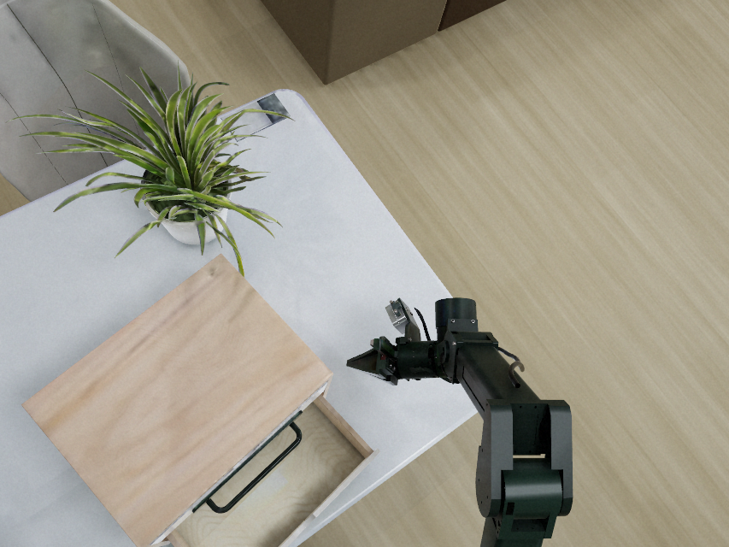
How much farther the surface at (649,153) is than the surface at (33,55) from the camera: 1.2 meters.
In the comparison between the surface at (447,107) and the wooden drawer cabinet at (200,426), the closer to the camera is the wooden drawer cabinet at (200,426).
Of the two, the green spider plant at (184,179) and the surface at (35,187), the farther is the surface at (35,187).
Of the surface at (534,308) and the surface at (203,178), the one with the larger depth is the surface at (534,308).
